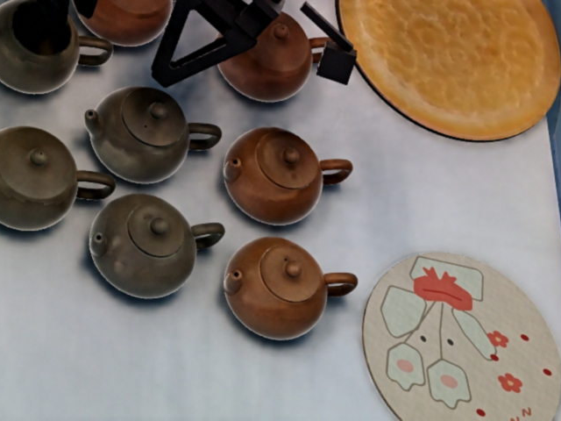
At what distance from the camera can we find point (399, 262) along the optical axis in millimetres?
1837

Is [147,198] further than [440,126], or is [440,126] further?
[440,126]

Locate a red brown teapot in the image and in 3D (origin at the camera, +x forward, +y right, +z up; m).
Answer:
(285,320), at (1.729, 0.004, -0.082)

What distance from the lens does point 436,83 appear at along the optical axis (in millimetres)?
1939

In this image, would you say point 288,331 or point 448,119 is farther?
point 448,119

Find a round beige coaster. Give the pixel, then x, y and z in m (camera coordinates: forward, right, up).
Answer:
[453,328], at (1.829, 0.137, -0.093)

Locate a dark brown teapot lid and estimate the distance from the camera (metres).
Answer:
(163, 228), 1.697 metres

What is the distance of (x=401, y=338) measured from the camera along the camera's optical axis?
1.80 metres

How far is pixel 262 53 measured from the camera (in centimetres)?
182.3

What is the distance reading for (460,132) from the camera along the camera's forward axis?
1925mm

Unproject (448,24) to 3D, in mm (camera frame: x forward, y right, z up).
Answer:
(1976, 143, 159)

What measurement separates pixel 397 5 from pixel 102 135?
34.0 centimetres

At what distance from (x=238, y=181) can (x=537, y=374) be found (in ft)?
0.95

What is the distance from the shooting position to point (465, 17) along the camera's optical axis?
1.99m

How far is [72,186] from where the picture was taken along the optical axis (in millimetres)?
1700

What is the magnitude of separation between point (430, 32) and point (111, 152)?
35.3cm

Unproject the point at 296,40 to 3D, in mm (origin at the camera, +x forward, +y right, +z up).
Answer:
(1841, 13, 135)

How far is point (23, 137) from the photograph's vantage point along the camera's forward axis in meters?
1.70

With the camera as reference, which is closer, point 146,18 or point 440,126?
point 146,18

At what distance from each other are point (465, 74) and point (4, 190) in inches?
18.32
